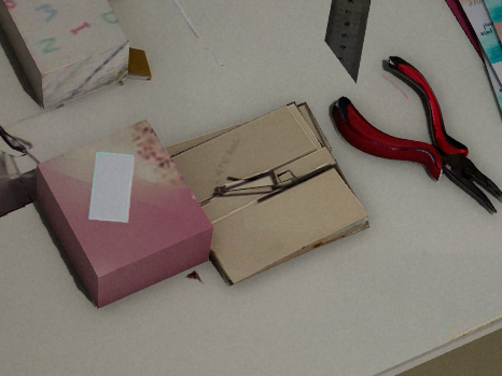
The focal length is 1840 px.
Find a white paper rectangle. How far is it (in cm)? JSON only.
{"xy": [113, 202], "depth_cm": 118.5}
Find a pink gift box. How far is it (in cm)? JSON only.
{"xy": [183, 240], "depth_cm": 117.7}
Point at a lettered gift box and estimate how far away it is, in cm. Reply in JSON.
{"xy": [46, 27], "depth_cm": 124.4}
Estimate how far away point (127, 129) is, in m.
1.21
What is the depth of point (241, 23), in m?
1.32
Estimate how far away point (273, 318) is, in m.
1.21
